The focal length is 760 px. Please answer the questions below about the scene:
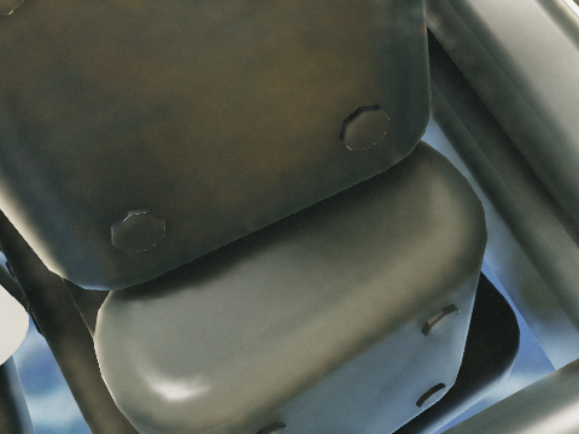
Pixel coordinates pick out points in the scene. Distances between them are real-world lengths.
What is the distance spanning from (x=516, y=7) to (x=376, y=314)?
0.177 feet

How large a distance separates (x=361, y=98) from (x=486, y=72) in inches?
1.12

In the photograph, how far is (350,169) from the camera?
11.3 centimetres

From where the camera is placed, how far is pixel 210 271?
0.390 ft

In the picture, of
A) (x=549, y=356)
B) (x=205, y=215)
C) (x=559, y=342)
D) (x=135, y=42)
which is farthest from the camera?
(x=549, y=356)

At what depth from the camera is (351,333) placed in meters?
0.113

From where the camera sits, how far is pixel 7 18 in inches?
3.02

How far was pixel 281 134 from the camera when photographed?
0.337 ft

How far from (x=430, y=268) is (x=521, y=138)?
2.5 centimetres

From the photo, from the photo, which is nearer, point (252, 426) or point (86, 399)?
point (252, 426)

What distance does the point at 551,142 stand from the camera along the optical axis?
11.1 cm

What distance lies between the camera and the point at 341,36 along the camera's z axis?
0.095 m

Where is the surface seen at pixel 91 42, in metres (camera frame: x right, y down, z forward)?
(-0.021, -0.019, 0.082)

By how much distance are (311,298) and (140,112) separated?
0.040m

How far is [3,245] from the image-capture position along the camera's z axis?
0.210m

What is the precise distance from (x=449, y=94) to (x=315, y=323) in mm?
49

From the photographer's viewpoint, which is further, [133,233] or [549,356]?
[549,356]

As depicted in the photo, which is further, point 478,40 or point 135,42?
point 478,40

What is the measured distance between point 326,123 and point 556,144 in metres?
0.035

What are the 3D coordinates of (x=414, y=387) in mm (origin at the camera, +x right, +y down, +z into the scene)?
(25, 34, 150)

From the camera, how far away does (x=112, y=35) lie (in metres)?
0.083

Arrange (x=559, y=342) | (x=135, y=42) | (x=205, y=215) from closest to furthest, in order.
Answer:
(x=135, y=42), (x=205, y=215), (x=559, y=342)

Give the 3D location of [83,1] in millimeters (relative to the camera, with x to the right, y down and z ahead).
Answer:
(-21, -22, 79)
